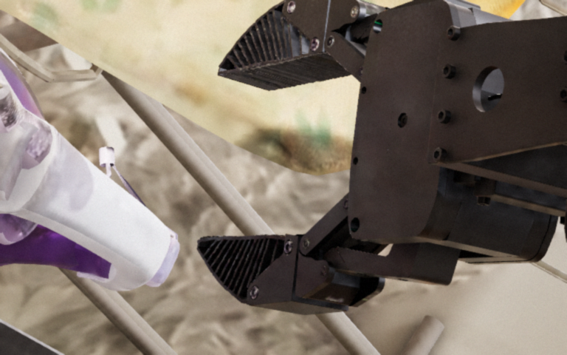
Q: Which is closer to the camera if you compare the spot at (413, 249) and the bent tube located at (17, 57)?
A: The spot at (413, 249)
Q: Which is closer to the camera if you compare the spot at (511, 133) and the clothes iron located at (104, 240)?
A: The spot at (511, 133)
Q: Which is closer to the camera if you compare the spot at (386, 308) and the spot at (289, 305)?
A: The spot at (289, 305)
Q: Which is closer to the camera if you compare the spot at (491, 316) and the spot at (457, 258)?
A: The spot at (457, 258)
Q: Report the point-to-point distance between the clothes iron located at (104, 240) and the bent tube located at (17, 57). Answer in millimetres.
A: 161 mm
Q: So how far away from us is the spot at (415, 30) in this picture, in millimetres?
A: 610 mm
